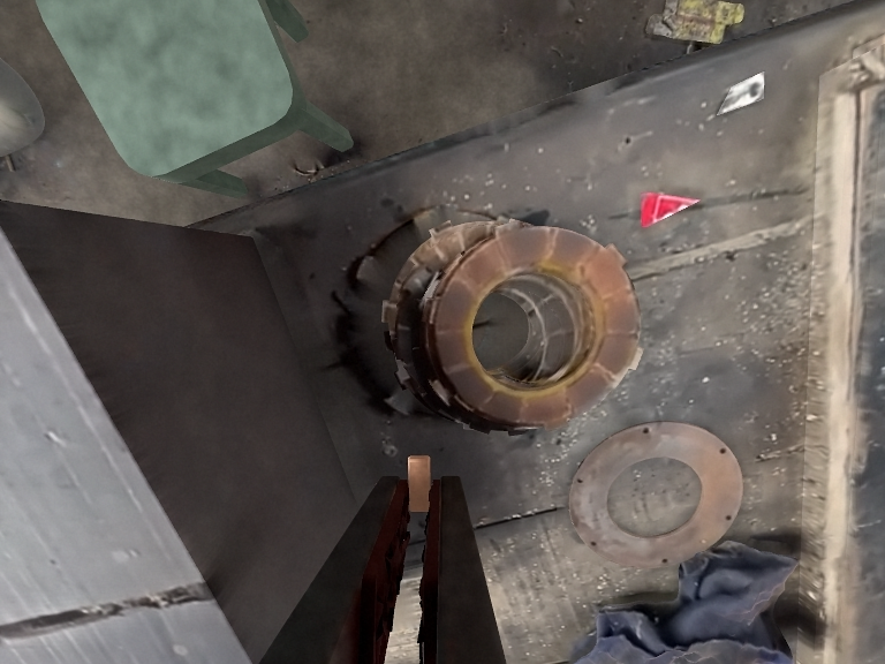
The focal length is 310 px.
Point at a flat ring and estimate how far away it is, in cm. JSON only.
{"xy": [647, 437], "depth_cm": 18.2}
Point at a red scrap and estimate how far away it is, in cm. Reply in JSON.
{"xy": [650, 202], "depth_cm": 15.1}
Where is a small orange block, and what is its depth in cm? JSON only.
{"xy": [420, 484], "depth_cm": 8.0}
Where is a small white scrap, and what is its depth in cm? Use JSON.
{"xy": [756, 90], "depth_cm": 14.0}
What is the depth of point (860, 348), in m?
0.160
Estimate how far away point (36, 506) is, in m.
0.087
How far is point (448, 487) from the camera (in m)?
0.075
